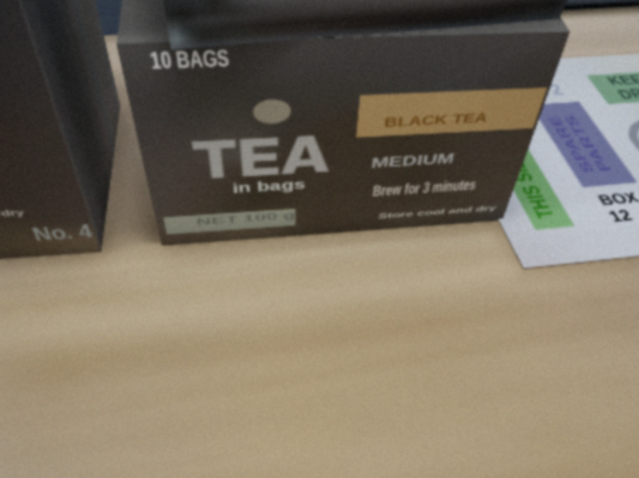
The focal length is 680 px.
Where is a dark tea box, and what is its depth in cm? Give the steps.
Location: (388, 119)
Edge pixels: (126, 89), (524, 160)
Apparent span = sqrt((524 - 126)^2 + (160 - 89)^2) = 404 px
True span: about 14.8 cm
Distance from the camera = focal length * true span / apparent span = 680 * 14.8 / 404 = 24.9 cm
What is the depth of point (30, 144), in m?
0.22
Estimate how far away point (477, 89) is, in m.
0.23
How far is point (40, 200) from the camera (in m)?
0.24
